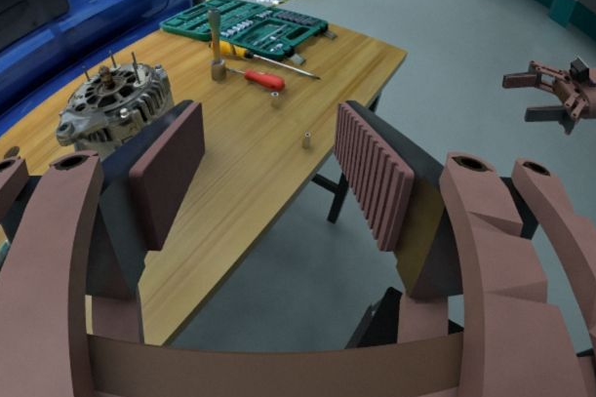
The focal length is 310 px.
Gripper needs to go left or right to reach the point at (559, 113)?
Right.
Of the red handled screwdriver at pixel (269, 80) and the point at (113, 118), which is nearer to your fingertips?
The point at (113, 118).
Left or right: where is the point at (112, 127) relative to the jaws?
Left.
Along the tool's pointing axis, how far past the tip is the point at (559, 113)? In centimeters, please.
16.2 cm.
